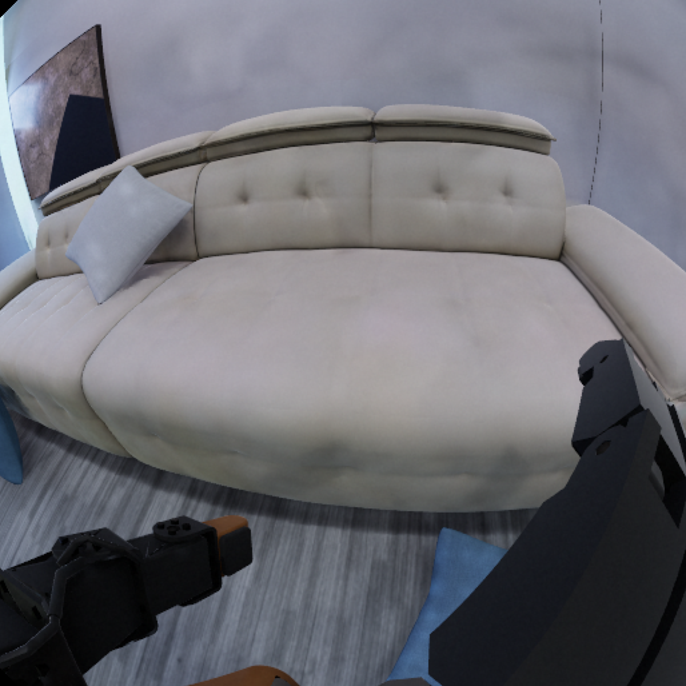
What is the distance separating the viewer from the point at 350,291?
0.71m

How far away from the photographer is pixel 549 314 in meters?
0.59

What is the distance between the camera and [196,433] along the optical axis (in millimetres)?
562

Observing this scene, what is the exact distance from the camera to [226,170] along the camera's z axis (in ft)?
3.15

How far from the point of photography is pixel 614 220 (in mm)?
741

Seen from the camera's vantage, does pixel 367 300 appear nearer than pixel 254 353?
No

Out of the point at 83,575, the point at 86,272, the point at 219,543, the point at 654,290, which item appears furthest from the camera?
the point at 86,272

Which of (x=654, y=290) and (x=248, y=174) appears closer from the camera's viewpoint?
(x=654, y=290)

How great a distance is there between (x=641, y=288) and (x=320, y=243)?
0.87 m

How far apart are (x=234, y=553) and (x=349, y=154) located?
1.01 m

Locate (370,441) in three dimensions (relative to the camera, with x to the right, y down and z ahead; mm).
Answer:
(42, 152, 494)

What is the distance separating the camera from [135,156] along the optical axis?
1.02 m

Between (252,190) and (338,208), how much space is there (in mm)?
288

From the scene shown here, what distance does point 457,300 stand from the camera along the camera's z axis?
66.2cm

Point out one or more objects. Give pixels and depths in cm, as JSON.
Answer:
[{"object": "gray cushion", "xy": [124, 250], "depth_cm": 85.5}, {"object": "blue cushion", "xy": [7, 454], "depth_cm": 72.0}]

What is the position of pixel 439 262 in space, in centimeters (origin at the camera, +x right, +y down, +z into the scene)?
(25.1, -21.1, 81.7)

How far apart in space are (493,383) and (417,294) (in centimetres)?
28.0

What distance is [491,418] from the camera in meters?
0.45
